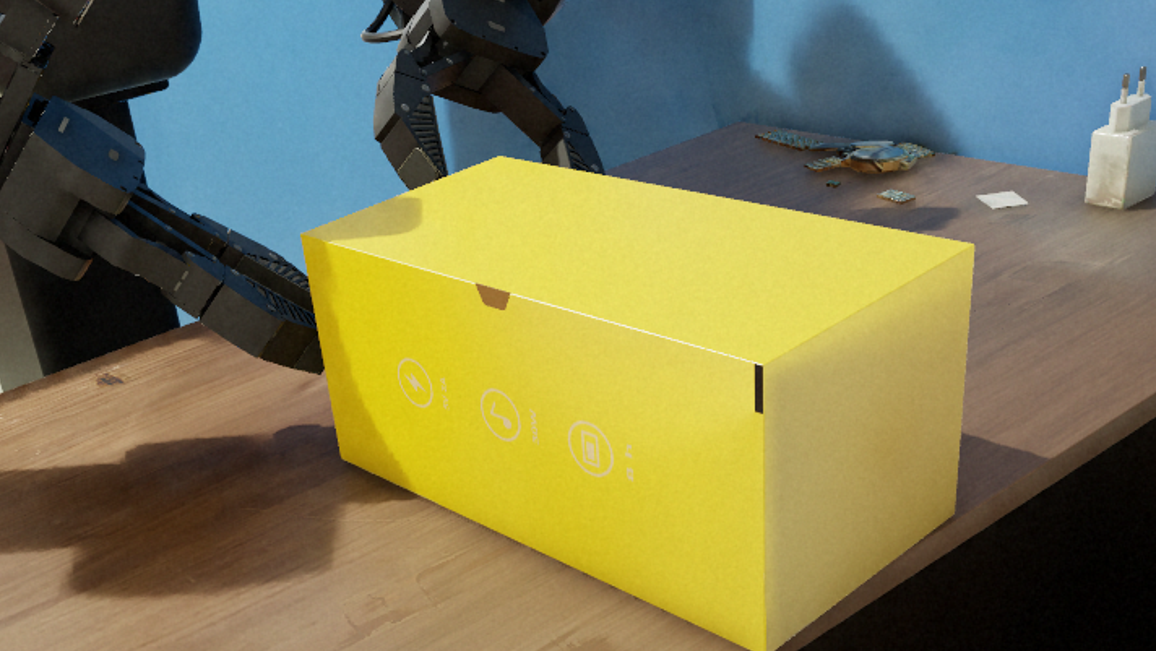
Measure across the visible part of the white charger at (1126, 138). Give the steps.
Physical size ≈ 7.2 cm
Opposite edges: (1117, 209), (1132, 94)
Size in pixels = √((1132 − 1117)² + (209 − 94)²) = 116 px
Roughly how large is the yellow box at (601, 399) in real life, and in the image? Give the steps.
Physical size ≈ 29.5 cm
Opposite edges: (321, 348), (957, 466)
Size in pixels = √((957 − 321)² + (466 − 348)²) = 647 px
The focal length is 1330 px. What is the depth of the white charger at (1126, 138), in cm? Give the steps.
Distance from the camera = focal length × physical size / size in pixels = 1330 × 7.2 / 116 = 82.6 cm
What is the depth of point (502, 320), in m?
0.546
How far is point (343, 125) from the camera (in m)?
1.722
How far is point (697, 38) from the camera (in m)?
1.173
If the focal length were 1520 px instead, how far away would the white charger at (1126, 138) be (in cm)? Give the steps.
Distance from the camera = focal length × physical size / size in pixels = 1520 × 7.2 / 116 = 94.3 cm
